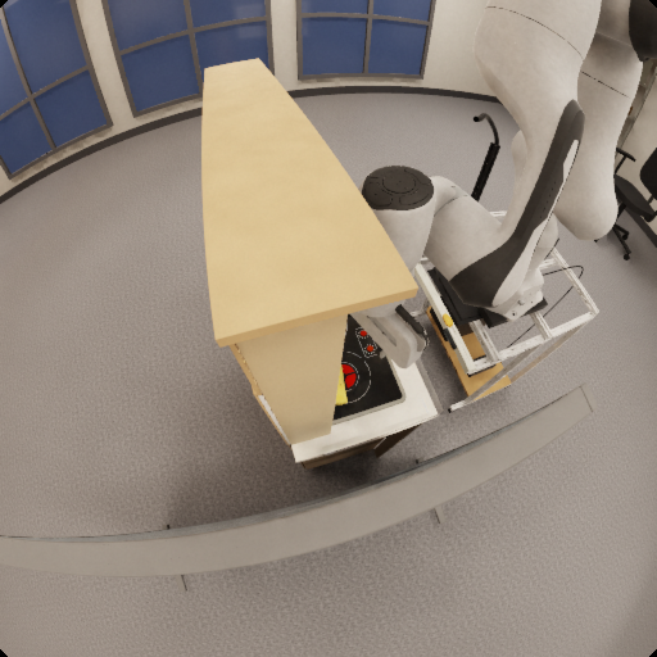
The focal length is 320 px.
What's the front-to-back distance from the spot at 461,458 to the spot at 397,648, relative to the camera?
By about 16 inches.
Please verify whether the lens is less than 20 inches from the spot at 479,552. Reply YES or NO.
NO
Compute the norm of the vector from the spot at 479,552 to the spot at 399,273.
Roughly 50 inches.
